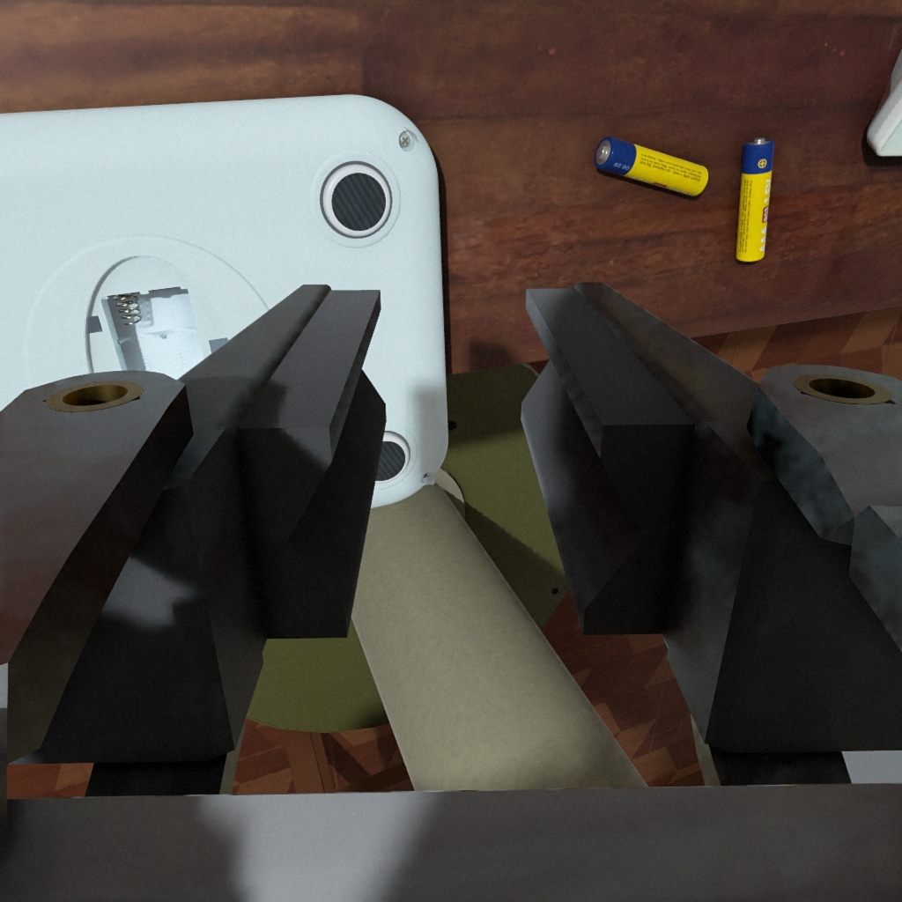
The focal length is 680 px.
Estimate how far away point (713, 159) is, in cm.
24.9
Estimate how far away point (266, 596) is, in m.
0.062
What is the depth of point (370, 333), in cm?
8.8
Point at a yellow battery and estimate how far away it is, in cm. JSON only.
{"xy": [757, 179], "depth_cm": 24.9}
